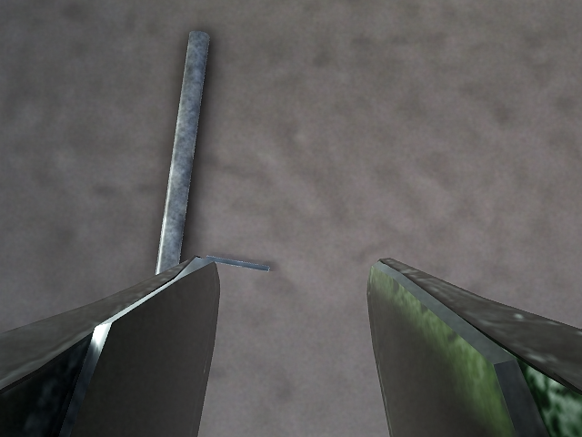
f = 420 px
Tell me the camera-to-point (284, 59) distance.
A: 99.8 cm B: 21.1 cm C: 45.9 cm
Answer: B
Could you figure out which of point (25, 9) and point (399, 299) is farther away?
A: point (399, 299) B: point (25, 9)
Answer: B
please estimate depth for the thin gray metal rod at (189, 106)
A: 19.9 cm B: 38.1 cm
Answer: A
